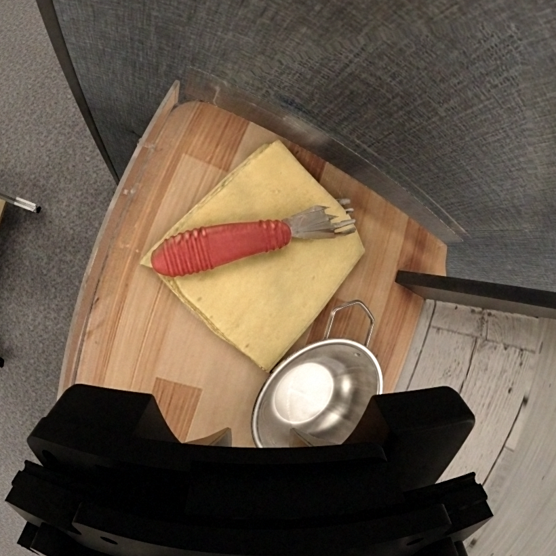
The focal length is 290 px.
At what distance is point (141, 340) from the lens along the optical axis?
156 mm

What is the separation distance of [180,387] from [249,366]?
47 millimetres

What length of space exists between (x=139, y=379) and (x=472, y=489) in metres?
0.173

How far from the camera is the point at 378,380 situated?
7.53 inches

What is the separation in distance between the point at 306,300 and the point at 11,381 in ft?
2.916

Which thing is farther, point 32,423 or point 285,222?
point 32,423

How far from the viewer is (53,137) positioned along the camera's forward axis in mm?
558

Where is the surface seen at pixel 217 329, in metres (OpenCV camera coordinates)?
(-0.035, 0.030, 0.166)

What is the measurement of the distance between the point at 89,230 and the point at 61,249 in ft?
0.303

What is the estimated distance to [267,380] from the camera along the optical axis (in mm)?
156

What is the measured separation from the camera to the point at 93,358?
5.66 inches

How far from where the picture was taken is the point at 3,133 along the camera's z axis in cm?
48.5

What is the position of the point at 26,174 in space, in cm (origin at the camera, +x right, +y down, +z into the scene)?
(-67.0, -28.4, 53.6)

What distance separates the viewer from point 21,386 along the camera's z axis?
1.808ft

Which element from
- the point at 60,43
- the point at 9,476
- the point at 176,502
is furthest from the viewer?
the point at 9,476

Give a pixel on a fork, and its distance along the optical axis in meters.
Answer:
[220, 245], 0.151 meters

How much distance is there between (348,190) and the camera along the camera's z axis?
0.206 metres

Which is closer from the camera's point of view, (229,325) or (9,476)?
(229,325)
